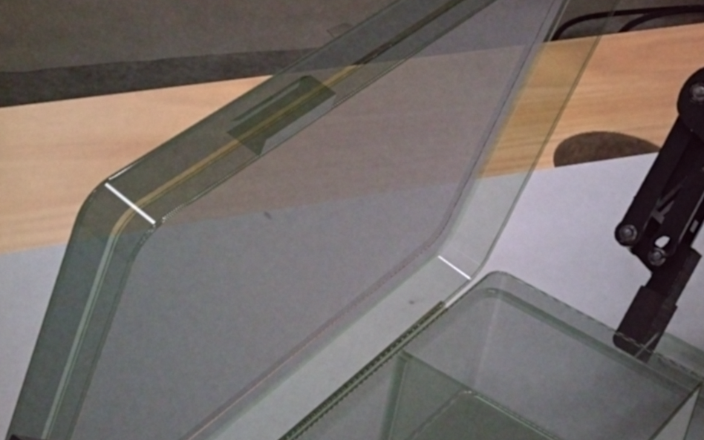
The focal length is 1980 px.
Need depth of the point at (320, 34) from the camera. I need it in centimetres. 208 centimetres.
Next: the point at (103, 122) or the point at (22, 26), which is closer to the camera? The point at (103, 122).
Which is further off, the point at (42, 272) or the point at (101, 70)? The point at (101, 70).
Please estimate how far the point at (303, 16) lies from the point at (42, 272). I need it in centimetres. 155 centimetres.
